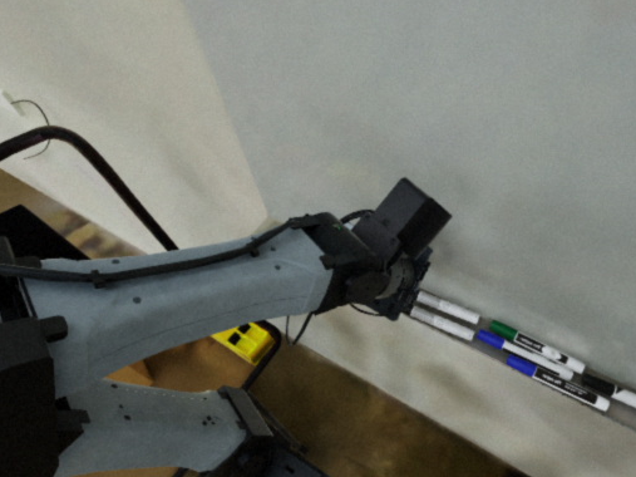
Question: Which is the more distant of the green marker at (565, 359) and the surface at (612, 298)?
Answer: The green marker at (565, 359).

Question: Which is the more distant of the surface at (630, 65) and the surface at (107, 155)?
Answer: The surface at (107, 155).

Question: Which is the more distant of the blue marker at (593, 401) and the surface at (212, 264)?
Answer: The blue marker at (593, 401).

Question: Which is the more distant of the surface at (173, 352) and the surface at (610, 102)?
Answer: The surface at (173, 352).

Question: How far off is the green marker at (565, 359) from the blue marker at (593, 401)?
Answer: 6.2 cm.

